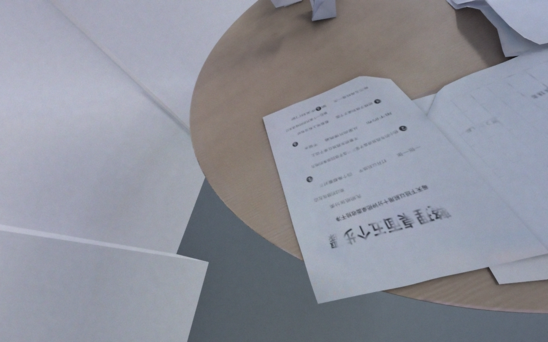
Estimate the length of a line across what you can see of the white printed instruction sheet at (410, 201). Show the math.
Physical span ≈ 27.5 cm
Endpoints: (375, 77), (432, 279)
Span in pixels = √((432 - 375)² + (279 - 77)²) = 210 px
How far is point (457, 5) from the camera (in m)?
0.339
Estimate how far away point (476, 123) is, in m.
0.241
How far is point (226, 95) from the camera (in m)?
0.427
